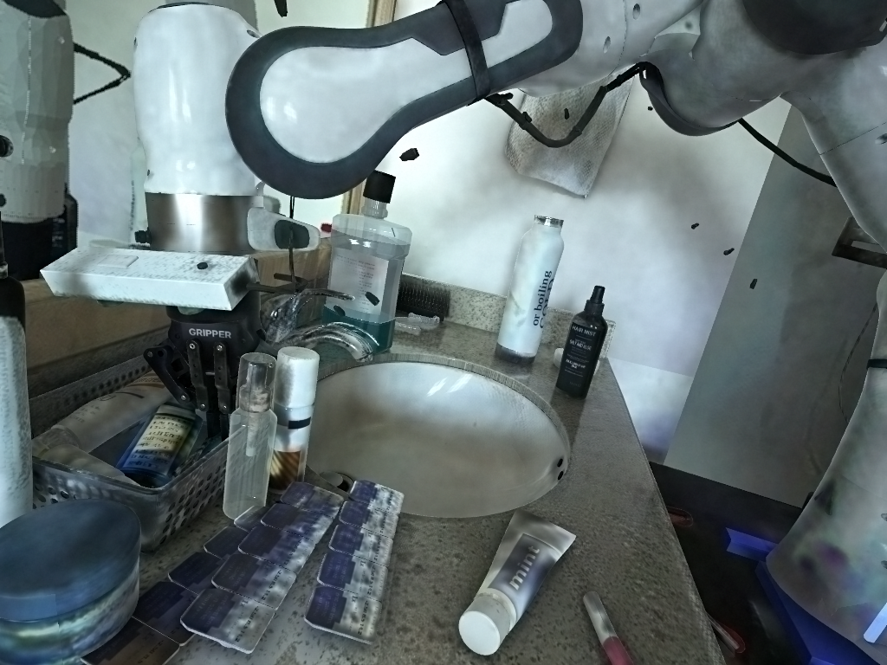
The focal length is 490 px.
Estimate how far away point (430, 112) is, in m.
0.327
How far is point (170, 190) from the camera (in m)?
0.363
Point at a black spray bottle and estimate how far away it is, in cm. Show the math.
Position in the image: (582, 371)
Edge pixels: (570, 398), (592, 313)
Size in the image = sqrt((592 - 570)**2 + (398 - 313)**2) = 88 px
Real size ~ 13.5 cm
Distance = focal length * real size / size in the image = 490 * 13.5 / 88 = 75.2 cm
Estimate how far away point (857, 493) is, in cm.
48.4
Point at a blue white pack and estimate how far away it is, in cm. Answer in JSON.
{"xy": [355, 595], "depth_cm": 32.1}
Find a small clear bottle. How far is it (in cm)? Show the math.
Position in the image: (252, 478)
Edge pixels: (226, 463), (271, 467)
Size in the image = sqrt((271 - 226)**2 + (467 - 463)**2) = 45 px
Real size ~ 3.3 cm
Distance = focal length * real size / size in the image = 490 * 3.3 / 45 = 35.9 cm
